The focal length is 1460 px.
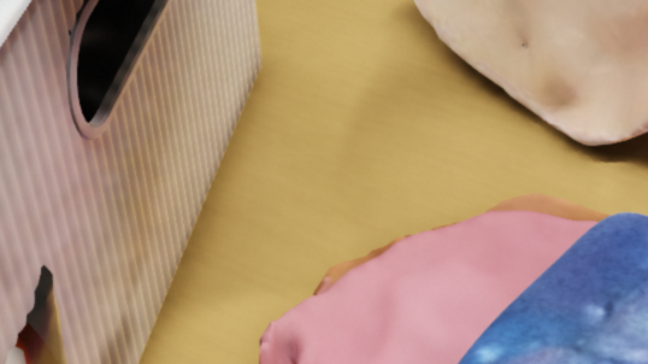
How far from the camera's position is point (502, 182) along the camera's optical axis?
0.540 metres

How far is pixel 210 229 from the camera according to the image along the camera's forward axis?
21.13 inches

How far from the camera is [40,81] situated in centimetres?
38.3

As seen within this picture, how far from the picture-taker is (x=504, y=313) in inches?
16.91

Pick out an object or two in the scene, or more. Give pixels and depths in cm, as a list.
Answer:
- peach cloth (611, 33): 52.3 cm
- blue sponge (643, 311): 41.9 cm

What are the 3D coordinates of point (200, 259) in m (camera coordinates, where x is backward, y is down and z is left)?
(-0.525, 0.027, 0.043)

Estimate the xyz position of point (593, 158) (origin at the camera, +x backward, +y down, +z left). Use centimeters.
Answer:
(-54.5, -0.9, -10.2)

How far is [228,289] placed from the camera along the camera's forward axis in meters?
0.511

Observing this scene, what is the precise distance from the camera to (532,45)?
0.547 meters

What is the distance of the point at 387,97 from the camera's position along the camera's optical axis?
0.588 metres

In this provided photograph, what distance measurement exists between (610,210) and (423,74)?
0.370ft

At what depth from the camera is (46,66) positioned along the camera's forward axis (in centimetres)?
38.6
